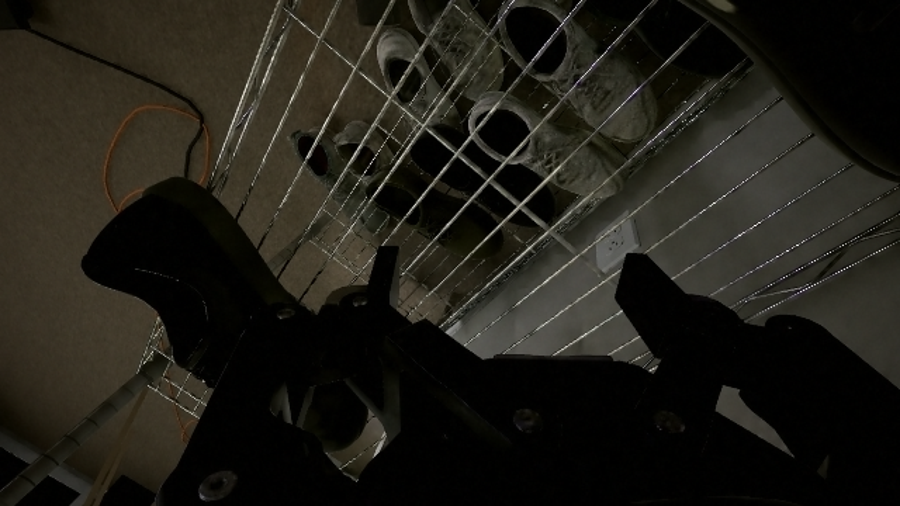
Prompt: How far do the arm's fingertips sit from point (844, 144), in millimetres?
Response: About 189 millimetres straight-line.

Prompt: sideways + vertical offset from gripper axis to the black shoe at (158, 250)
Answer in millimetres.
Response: Move the gripper 251 millimetres to the left and 64 millimetres down.

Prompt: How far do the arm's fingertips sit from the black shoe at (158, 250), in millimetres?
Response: About 302 millimetres straight-line.

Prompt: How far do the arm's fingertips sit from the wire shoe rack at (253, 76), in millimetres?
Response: About 255 millimetres straight-line.

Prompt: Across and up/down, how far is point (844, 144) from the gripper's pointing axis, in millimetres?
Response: The sideways and vertical offset from the gripper's axis to point (844, 144) is 178 millimetres to the right and 37 millimetres up.

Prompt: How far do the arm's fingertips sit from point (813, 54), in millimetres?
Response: About 157 millimetres straight-line.

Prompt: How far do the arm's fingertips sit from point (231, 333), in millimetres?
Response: About 294 millimetres straight-line.

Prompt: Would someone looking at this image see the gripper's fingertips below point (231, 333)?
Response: No.

